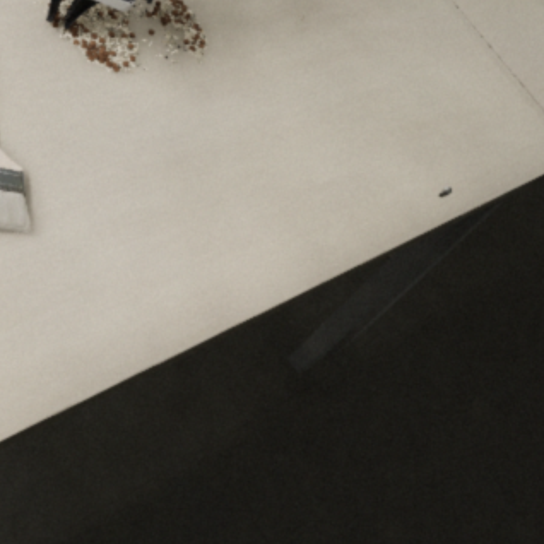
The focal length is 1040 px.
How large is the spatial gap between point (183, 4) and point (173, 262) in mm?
414

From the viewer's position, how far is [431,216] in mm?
1346

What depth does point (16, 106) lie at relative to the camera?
1.105 metres

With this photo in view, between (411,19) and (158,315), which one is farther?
(411,19)

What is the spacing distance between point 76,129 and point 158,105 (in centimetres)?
12.1

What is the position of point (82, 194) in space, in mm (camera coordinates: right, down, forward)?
(-196, -81, 1084)

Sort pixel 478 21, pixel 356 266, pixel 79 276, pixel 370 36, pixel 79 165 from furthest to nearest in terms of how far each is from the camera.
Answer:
pixel 478 21
pixel 370 36
pixel 356 266
pixel 79 165
pixel 79 276

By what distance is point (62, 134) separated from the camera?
1115mm

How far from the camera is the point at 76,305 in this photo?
39.59 inches

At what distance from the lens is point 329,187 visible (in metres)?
1.278

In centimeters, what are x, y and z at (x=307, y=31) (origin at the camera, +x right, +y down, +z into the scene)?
(4.9, -33.4, 143.5)

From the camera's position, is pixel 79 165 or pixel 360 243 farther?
pixel 360 243

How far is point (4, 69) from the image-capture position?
1126 millimetres

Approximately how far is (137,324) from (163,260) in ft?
0.290

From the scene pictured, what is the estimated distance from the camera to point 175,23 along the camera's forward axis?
1301mm

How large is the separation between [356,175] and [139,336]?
0.422 meters

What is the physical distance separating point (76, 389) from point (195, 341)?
144mm

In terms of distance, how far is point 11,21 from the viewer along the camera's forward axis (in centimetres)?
117.0

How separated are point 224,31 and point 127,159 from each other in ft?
0.972

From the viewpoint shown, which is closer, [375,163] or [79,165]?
[79,165]

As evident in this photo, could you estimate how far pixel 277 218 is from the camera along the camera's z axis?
120.5 centimetres

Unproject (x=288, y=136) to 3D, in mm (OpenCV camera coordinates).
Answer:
(20, -170, 1294)

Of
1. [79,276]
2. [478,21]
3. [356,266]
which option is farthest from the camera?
[478,21]
